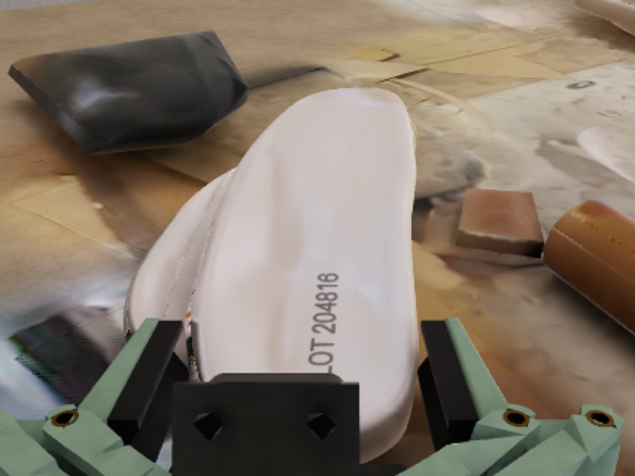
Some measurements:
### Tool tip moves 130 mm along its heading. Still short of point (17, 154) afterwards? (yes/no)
yes

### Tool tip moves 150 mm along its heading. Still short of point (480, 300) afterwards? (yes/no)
no

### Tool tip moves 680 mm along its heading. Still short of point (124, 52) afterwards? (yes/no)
no

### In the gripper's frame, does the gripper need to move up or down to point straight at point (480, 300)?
down

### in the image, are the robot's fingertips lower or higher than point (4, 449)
higher

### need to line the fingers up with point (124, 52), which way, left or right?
left

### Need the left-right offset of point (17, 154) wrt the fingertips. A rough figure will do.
0.21 m left

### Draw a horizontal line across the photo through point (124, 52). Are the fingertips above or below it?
below

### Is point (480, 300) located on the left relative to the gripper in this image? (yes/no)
no

